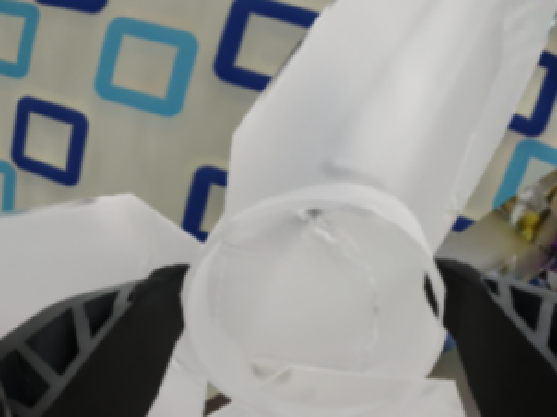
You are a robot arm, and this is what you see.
What is the distance between the camera and point (332, 131)?
(a) 21.2 centimetres
(b) 10.4 centimetres
(c) 5.1 centimetres
Answer: b
how far between point (478, 78) and point (43, 96)
(a) 4.1 centimetres
(b) 7.1 centimetres
(c) 21.3 centimetres
(d) 12.3 centimetres
Answer: c
Let me know the depth of point (338, 43).
(a) 9.6 centimetres
(b) 19.9 centimetres
Answer: a
What distance separates point (478, 78) from the camera?
(a) 2.6 centimetres
(b) 5.6 centimetres
(c) 12.1 centimetres
Answer: c
